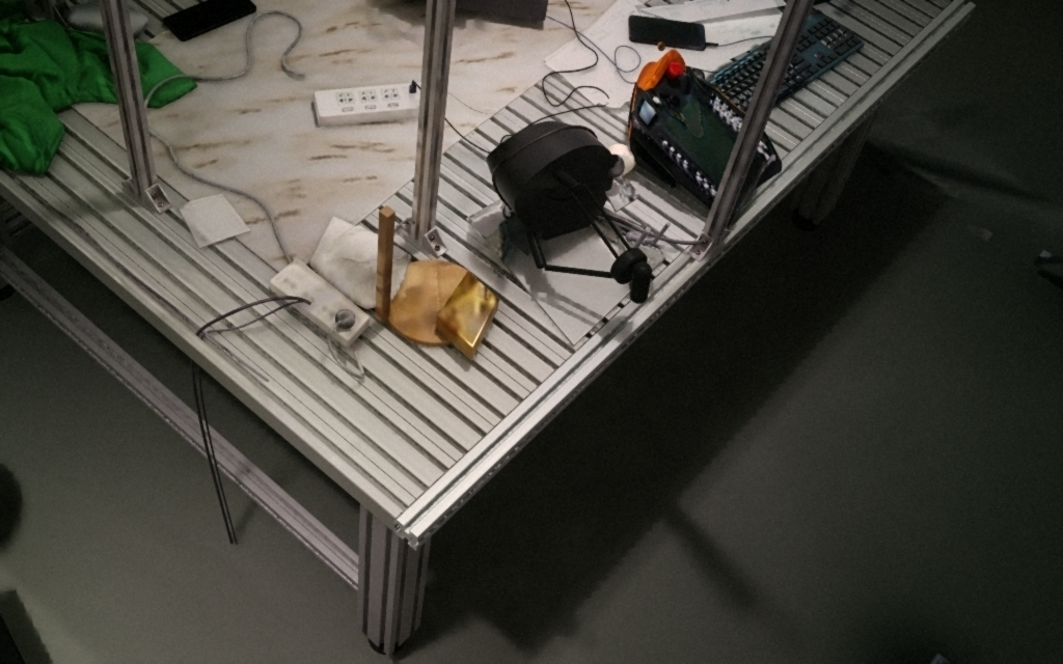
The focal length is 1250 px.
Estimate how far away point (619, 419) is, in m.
2.90
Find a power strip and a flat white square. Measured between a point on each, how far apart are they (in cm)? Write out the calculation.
Power strip: pixel (330, 306), depth ≈ 203.3 cm
Flat white square: pixel (209, 214), depth ≈ 213.9 cm
Offset in the image plane ≈ 27.6 cm
Depth offset = 213.9 − 203.3 = 10.6 cm
Distance = √(offset in the image plane² + depth offset²) = √(27.6² + 10.6²) = 29.6 cm
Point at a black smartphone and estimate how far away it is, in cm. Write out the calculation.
Position in the image: (689, 34)
Opposite edges: (628, 28), (705, 38)
Size in pixels = √((705 − 628)² + (38 − 28)²) = 78 px
Real size ≈ 16.2 cm
Distance = focal length × real size ÷ size in pixels = 1250 × 16.2 ÷ 78 = 259.6 cm
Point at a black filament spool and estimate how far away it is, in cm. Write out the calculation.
Position in the image: (540, 250)
Opposite edges: (503, 141), (640, 303)
Size in pixels = √((640 − 503)² + (303 − 141)²) = 212 px
Real size ≈ 34.5 cm
Distance = focal length × real size ÷ size in pixels = 1250 × 34.5 ÷ 212 = 203.4 cm
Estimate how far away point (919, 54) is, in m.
2.65
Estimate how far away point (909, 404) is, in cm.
303.1
